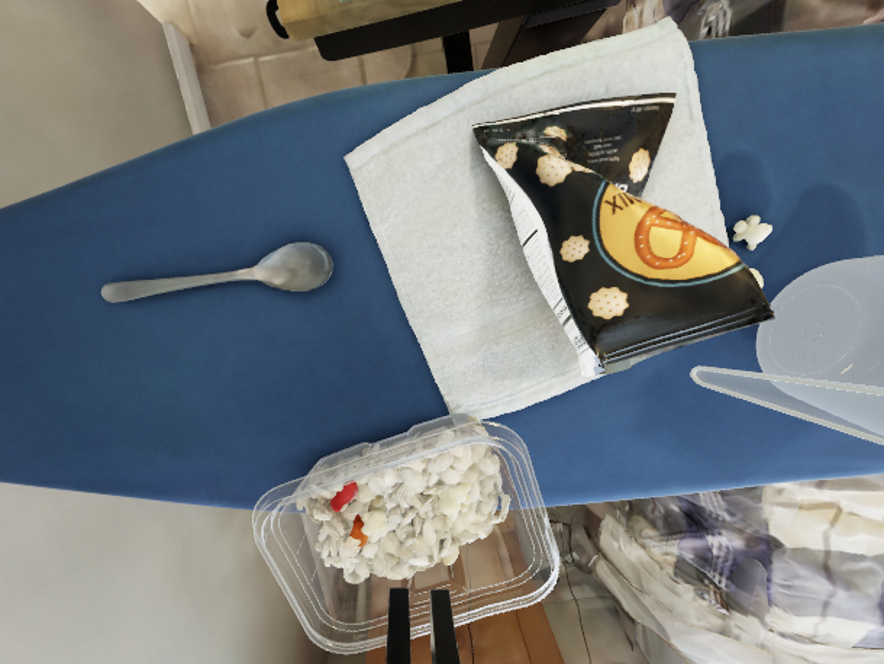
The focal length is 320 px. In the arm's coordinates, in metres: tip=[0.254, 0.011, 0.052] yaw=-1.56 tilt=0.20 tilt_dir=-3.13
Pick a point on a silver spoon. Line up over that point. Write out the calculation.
Silver spoon: at (292, 273)
Going straight down, the gripper lands at: (413, 444)
Gap right in the picture ≈ -0.089 m
Gap up in the picture ≈ 0.116 m
Picture right, in the arm's axes = (cos(yaw), sin(yaw)) = (cos(-1.56), sin(-1.56)) = (0.011, -1.000)
Picture up, in the arm's axes = (-sin(yaw), cos(yaw)) = (1.000, 0.011)
Move = gap right · picture right + gap up · picture up = -0.089 · (0.011, -1.000) + 0.116 · (1.000, 0.011) = (0.115, 0.090) m
Target = tip + move = (0.254, 0.011) + (0.115, 0.090) = (0.369, 0.101) m
Length of the move = √(0.115² + 0.090²) = 0.146 m
Lined up already (within 0.02 m)? 0.146 ≥ 0.02, so no
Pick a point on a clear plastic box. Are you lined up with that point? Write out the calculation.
Clear plastic box: at (484, 584)
Going straight down, the gripper lands at: (413, 444)
Gap right in the picture ≈ 0.052 m
Gap up in the picture ≈ -0.099 m
Picture right, in the arm's axes = (cos(yaw), sin(yaw)) = (cos(-1.56), sin(-1.56)) = (0.011, -1.000)
Picture up, in the arm's axes = (-sin(yaw), cos(yaw)) = (1.000, 0.011)
Move = gap right · picture right + gap up · picture up = 0.052 · (0.011, -1.000) + (-0.099) · (1.000, 0.011) = (-0.098, -0.053) m
Target = tip + move = (0.254, 0.011) + (-0.098, -0.053) = (0.156, -0.042) m
Length of the move = √((-0.098)² + (-0.053)²) = 0.111 m
Lined up (within 0.02 m)? 0.111 ≥ 0.02, so no
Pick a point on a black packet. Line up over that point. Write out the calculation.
Black packet: at (626, 289)
Going straight down, the gripper lands at: (413, 444)
Gap right in the picture ≈ 0.104 m
Gap up in the picture ≈ 0.113 m
Picture right, in the arm's axes = (cos(yaw), sin(yaw)) = (cos(-1.56), sin(-1.56)) = (0.011, -1.000)
Picture up, in the arm's axes = (-sin(yaw), cos(yaw)) = (1.000, 0.011)
Move = gap right · picture right + gap up · picture up = 0.104 · (0.011, -1.000) + 0.113 · (1.000, 0.011) = (0.114, -0.103) m
Target = tip + move = (0.254, 0.011) + (0.114, -0.103) = (0.368, -0.092) m
Length of the move = √(0.114² + (-0.103)²) = 0.154 m
Lined up already (within 0.02 m)? 0.154 ≥ 0.02, so no
